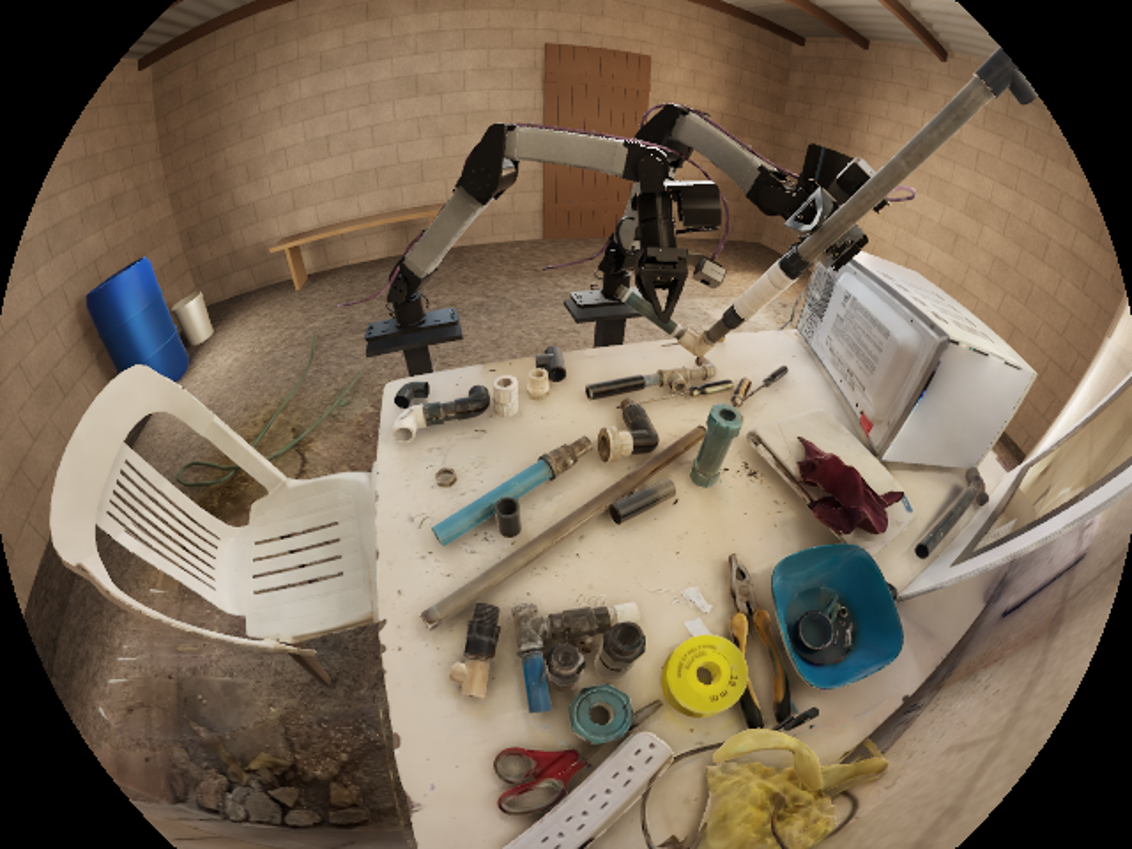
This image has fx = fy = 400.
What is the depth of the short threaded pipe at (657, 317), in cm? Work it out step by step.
Real span ≈ 11.5 cm
Opposite edges: (617, 289), (682, 335)
Span in the image = √((682 − 617)² + (335 − 289)²) = 80 px
Distance from the camera = focal length × real span / span in the image = 400 × 11.5 / 80 = 57.5 cm
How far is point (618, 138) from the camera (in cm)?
48.0
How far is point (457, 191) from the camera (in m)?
0.546
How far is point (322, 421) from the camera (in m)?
1.557
